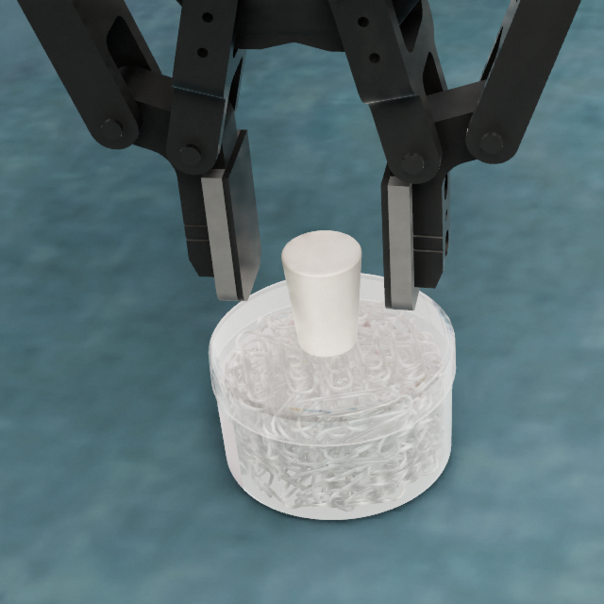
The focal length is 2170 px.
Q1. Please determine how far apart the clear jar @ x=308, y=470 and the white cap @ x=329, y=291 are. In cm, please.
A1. 4.5cm.

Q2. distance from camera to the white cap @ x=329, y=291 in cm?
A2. 52.6cm.

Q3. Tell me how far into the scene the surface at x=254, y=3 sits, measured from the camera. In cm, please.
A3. 47.7cm.

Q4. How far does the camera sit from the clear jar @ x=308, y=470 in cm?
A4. 53.4cm.

